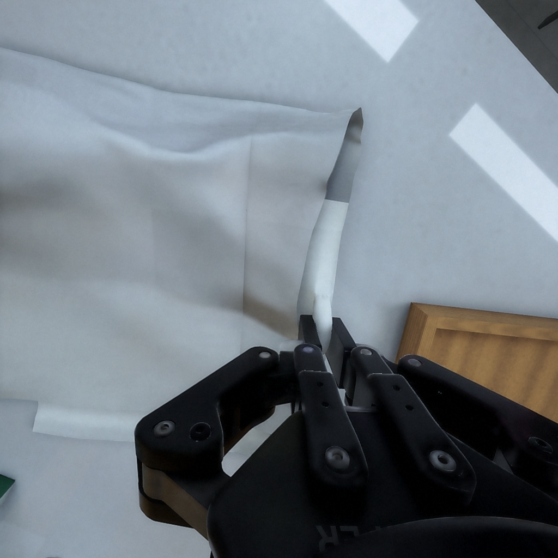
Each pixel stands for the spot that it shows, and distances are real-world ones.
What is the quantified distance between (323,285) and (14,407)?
260 millimetres

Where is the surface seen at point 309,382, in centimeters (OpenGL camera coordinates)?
(1.0, -3.3, -9.6)

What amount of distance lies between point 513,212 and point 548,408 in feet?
0.542

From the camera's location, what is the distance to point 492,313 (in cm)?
22.0

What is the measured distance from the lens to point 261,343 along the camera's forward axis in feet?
0.662

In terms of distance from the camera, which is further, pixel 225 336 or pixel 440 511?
pixel 225 336

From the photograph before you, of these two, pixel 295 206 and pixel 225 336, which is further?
pixel 225 336

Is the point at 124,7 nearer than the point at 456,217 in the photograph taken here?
Yes

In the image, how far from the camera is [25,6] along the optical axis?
16.4 centimetres

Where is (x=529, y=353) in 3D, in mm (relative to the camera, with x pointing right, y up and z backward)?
(189, -56, -227)

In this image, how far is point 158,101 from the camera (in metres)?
0.172

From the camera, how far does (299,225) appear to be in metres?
0.165

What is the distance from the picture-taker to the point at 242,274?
7.61 inches

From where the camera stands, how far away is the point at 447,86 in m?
0.181

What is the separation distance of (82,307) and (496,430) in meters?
0.233

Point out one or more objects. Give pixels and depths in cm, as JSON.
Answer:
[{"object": "wooden tray wall", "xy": [455, 321], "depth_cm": 19.8}]

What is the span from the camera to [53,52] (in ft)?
0.557

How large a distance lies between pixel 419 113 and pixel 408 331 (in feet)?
0.472
